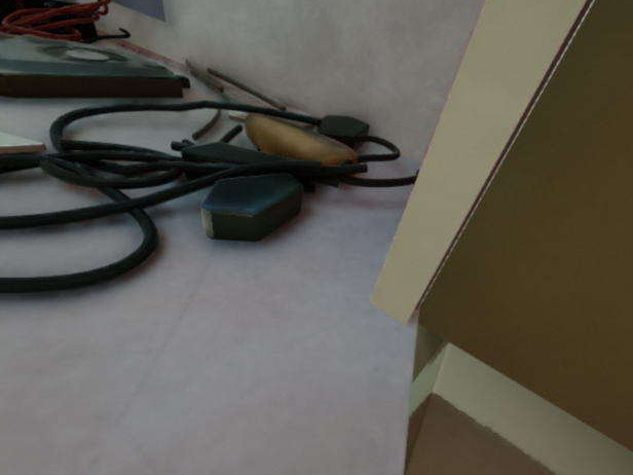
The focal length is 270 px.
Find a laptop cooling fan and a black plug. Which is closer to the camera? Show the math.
Laptop cooling fan: at (29, 68), depth ≈ 15.7 cm
Black plug: at (265, 198), depth ≈ 10.5 cm
Depths: 10.5 < 15.7
Closer to the camera: black plug
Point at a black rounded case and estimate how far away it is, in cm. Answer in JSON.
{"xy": [31, 5], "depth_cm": 25.5}
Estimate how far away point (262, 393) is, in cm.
6.6
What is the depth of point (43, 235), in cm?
8.8
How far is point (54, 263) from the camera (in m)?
0.081
